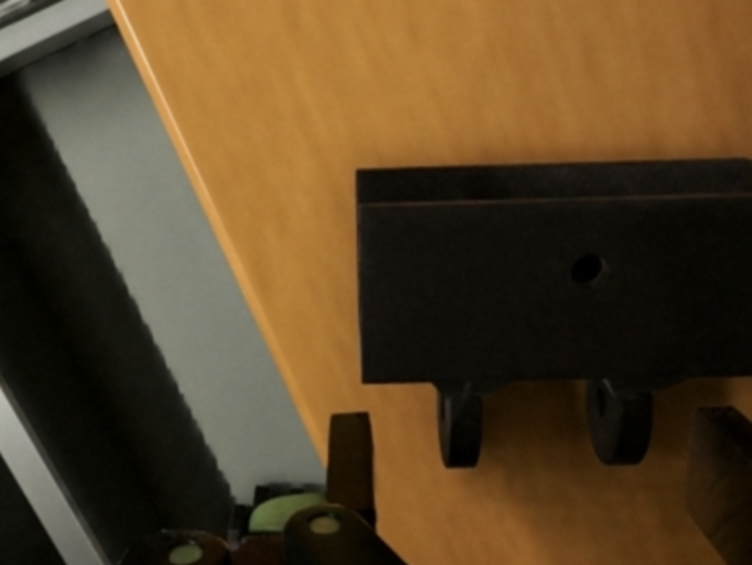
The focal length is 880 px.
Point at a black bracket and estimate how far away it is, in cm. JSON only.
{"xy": [450, 240], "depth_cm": 14.2}
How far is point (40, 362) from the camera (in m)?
0.42
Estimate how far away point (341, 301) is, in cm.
18.4
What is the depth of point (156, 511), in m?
0.48
